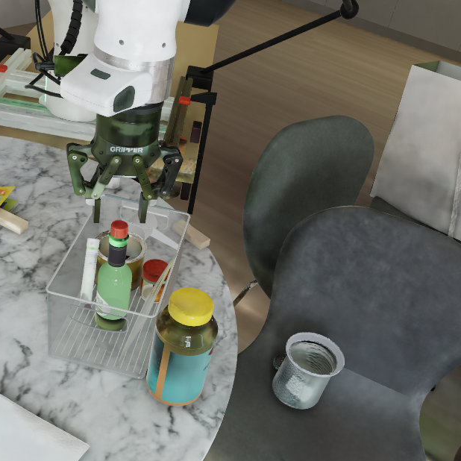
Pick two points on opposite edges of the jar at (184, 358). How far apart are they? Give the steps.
Real span ≈ 7.8 cm
Opposite edges: (150, 350), (208, 364)
Apparent span = sqrt((208 - 150)^2 + (364 - 350)^2) = 60 px
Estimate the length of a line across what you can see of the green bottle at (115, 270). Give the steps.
Real span ≈ 4.5 cm
Opposite edges: (99, 269), (131, 272)
Apparent span = sqrt((131 - 99)^2 + (272 - 269)^2) = 32 px
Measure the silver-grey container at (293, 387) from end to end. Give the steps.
Real span ≈ 16.1 cm
Opposite edges: (280, 401), (327, 338)
Apparent span = sqrt((327 - 280)^2 + (401 - 338)^2) = 79 px
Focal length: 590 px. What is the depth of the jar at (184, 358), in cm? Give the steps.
Distance from the camera = focal length * real span / apparent span = 590 * 7.8 / 60 = 76.7 cm
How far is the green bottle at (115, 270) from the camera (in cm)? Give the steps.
Distance from the camera = focal length * real span / apparent span = 590 * 4.5 / 32 = 83.0 cm
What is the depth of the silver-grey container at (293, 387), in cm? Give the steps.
Distance from the camera = focal length * real span / apparent span = 590 * 16.1 / 79 = 120.2 cm
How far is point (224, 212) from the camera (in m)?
2.560
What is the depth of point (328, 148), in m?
1.505
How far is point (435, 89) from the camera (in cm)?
165.7
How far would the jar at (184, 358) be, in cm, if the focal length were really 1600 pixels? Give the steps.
Distance from the camera = focal length * real span / apparent span = 1600 * 7.8 / 60 = 208.0 cm
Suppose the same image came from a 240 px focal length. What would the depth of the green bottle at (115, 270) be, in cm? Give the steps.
Distance from the camera = focal length * real span / apparent span = 240 * 4.5 / 32 = 33.8 cm
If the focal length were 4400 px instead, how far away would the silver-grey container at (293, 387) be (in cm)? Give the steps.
Distance from the camera = focal length * real span / apparent span = 4400 * 16.1 / 79 = 896.7 cm
